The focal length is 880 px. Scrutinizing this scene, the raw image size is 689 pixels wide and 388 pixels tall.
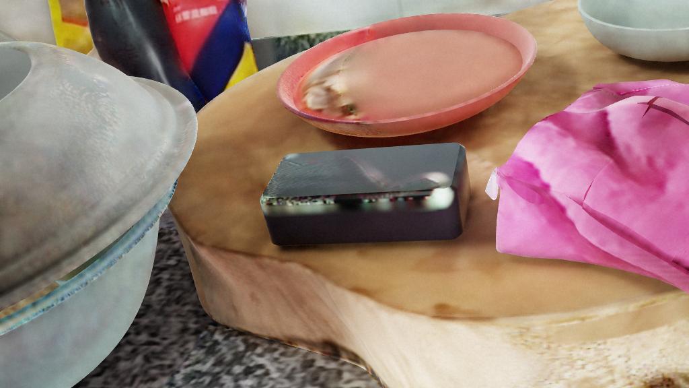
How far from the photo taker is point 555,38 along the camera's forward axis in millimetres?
669

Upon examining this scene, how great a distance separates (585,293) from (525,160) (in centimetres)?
6.8

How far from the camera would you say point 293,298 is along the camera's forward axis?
501 millimetres

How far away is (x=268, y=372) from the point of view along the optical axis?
20.41 inches

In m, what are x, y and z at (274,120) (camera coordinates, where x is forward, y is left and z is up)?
(0.641, 0.051, 0.053)

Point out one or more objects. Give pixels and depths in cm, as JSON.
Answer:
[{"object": "black rectangular block", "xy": [347, 197], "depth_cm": 46.3}]

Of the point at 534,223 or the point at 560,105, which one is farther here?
the point at 560,105

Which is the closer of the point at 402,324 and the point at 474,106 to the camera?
the point at 402,324

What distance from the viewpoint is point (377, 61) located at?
632 mm

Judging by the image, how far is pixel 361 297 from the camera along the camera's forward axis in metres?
0.439

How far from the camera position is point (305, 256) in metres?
0.480

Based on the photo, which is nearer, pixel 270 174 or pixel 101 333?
pixel 101 333

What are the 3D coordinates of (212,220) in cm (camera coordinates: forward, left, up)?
(53.6, 8.0, -1.6)

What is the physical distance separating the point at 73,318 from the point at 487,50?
1.070 ft

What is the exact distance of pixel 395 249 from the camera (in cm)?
46.8

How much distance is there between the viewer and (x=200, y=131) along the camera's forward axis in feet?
2.120

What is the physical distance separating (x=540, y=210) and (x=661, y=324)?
76mm

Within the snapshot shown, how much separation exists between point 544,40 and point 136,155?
13.19 inches
